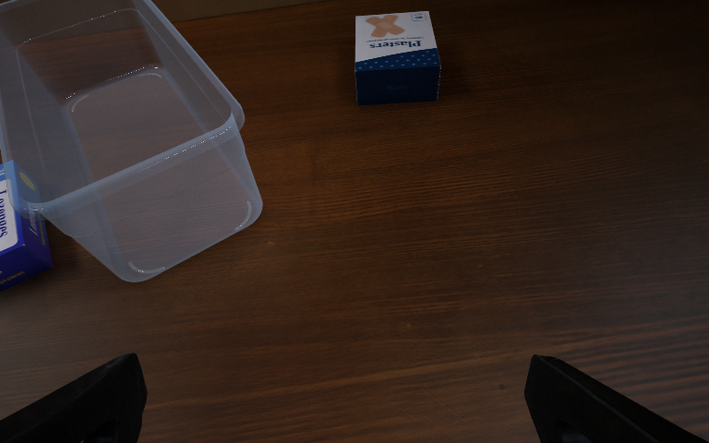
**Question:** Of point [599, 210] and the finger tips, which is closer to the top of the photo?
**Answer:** Point [599, 210].

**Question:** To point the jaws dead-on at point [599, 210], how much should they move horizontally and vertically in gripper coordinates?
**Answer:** Right: 189 mm and down: 39 mm.

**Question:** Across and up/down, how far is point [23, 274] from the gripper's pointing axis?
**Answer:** Left: 237 mm and down: 80 mm.

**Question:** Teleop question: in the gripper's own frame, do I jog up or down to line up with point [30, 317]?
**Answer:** Down.

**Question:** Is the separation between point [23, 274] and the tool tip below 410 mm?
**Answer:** Yes.

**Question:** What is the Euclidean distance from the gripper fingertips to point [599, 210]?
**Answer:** ~275 mm.

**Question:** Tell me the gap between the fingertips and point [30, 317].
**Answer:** ~285 mm.

